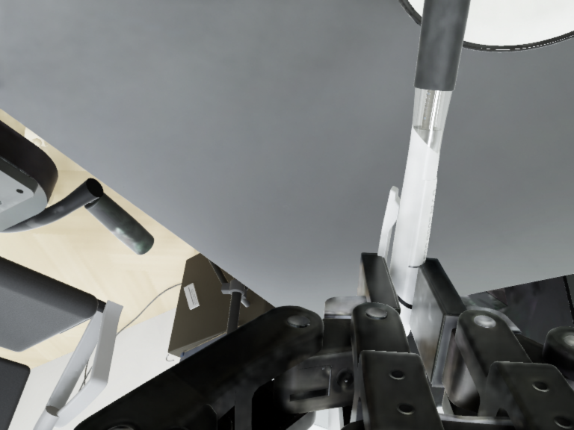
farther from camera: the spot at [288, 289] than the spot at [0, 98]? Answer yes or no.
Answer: yes
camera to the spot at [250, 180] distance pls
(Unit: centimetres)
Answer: about 41.1 cm
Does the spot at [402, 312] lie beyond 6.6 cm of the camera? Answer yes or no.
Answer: yes
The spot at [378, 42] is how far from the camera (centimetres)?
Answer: about 30.2 cm
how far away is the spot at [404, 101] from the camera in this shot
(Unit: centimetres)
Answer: about 33.7 cm
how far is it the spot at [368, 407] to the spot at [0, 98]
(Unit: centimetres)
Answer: about 35.7 cm
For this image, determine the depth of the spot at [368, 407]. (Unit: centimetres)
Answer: about 8.7 cm
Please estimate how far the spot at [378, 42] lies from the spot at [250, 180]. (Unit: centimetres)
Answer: about 15.3 cm
